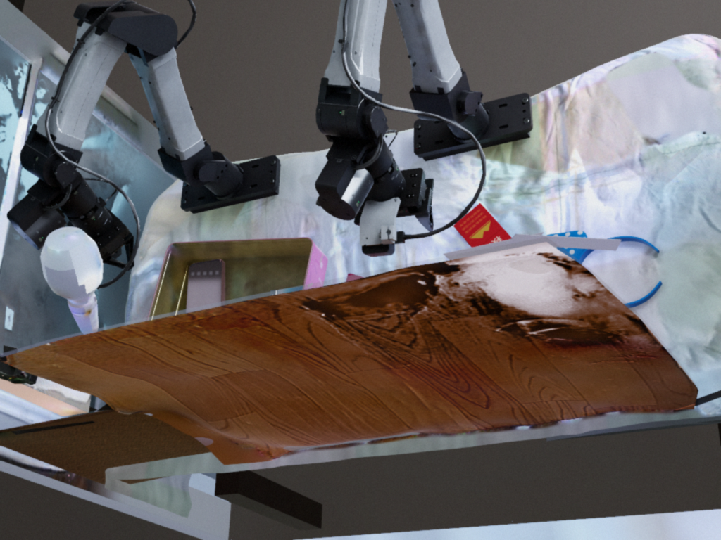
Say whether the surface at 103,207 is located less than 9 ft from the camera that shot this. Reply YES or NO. YES
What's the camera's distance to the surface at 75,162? about 5.1 ft
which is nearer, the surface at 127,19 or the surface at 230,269 the surface at 127,19
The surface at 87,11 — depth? about 5.0 ft
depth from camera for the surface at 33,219 about 5.1 ft
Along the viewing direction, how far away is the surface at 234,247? about 5.8 ft
